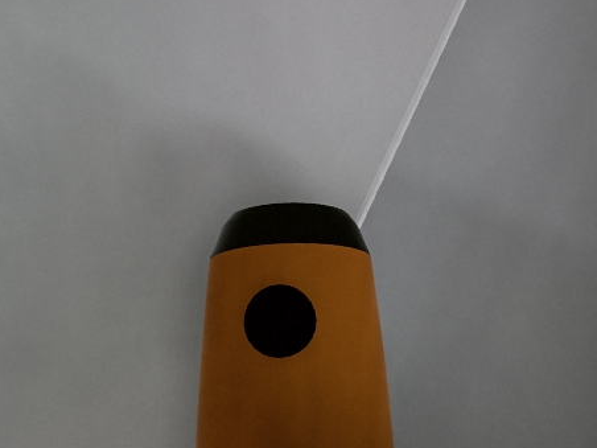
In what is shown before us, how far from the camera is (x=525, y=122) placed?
299 millimetres

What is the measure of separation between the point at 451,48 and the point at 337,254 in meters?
0.235

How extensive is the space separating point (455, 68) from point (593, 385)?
0.134 m

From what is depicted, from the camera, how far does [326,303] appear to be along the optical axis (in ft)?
0.295

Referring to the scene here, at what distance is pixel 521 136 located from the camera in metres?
0.298

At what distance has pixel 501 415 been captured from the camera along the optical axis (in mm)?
270

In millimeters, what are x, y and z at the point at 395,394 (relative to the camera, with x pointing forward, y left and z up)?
(272, -36, -63)

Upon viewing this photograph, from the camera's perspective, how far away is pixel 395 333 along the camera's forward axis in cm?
27.8

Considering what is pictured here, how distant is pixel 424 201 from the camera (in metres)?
0.291

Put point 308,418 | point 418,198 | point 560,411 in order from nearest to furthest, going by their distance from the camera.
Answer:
point 308,418, point 560,411, point 418,198

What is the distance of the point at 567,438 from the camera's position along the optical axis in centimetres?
26.8

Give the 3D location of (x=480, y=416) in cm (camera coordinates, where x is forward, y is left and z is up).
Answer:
(27.0, -6.6, -7.0)

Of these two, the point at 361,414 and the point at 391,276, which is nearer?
the point at 361,414

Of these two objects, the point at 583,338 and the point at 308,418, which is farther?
the point at 583,338

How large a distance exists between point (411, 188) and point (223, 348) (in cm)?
21.1

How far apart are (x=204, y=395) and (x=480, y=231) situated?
0.213m

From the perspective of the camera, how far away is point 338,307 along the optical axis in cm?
9.1

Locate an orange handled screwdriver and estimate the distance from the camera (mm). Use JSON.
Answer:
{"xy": [255, 434], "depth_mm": 85}
